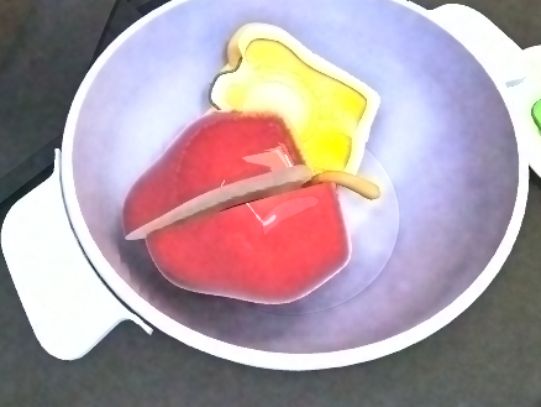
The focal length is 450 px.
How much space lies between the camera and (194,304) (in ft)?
0.409

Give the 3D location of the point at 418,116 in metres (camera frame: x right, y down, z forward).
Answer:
(0.052, -0.030, 0.148)

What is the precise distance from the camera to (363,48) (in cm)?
15.0

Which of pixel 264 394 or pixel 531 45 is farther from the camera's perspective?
pixel 531 45

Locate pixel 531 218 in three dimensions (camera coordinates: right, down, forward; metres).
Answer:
(0.100, 0.009, 0.152)

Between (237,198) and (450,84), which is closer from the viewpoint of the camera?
(237,198)

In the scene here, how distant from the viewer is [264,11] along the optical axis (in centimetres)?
14.2

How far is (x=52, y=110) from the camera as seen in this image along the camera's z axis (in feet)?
0.438

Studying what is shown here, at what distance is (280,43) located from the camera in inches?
5.22

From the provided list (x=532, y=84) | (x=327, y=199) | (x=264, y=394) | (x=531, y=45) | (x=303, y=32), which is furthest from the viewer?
(x=531, y=45)

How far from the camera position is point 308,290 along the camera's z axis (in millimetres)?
111

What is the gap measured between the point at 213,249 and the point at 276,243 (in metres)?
0.015

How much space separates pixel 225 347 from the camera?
82 mm

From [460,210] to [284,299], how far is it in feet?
0.201

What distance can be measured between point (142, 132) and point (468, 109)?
4.14 inches

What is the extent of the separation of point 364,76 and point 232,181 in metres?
0.085

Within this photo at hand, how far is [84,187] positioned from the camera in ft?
0.344
